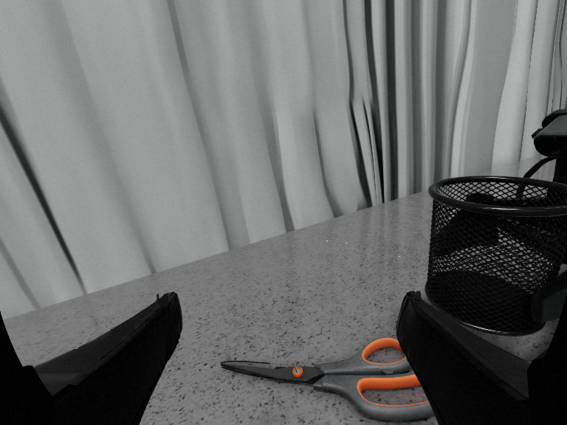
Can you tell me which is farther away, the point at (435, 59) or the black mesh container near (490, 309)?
the point at (435, 59)
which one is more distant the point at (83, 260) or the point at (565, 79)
the point at (565, 79)
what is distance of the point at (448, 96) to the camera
~79.0 cm
